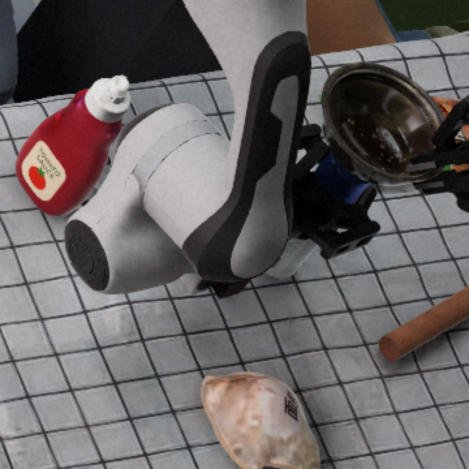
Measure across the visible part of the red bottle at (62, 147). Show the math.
Physical size ~ 7.5 cm
Edge pixels: (39, 125), (98, 180)
Size in pixels = sqrt((98 - 39)**2 + (180 - 125)**2) = 81 px
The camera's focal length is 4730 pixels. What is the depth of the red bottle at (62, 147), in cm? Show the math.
Depth = focal length * physical size / size in pixels = 4730 * 7.5 / 81 = 438.0 cm
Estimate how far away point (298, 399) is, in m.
4.401
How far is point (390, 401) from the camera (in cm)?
444.1
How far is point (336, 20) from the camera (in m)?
5.108
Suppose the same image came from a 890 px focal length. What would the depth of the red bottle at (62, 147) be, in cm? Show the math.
Depth = focal length * physical size / size in pixels = 890 * 7.5 / 81 = 82.4 cm
